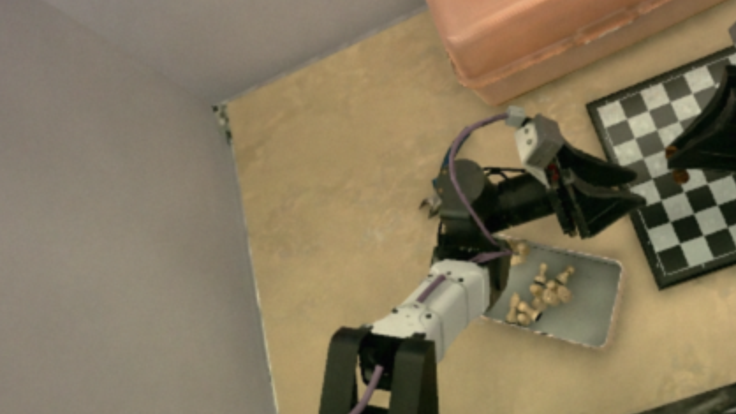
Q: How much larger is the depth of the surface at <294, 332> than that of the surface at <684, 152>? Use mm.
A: 376 mm
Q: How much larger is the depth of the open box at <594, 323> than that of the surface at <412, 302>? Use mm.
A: 251 mm
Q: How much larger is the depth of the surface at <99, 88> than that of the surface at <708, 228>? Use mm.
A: 171 mm
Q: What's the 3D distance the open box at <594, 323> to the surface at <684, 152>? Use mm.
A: 284 mm
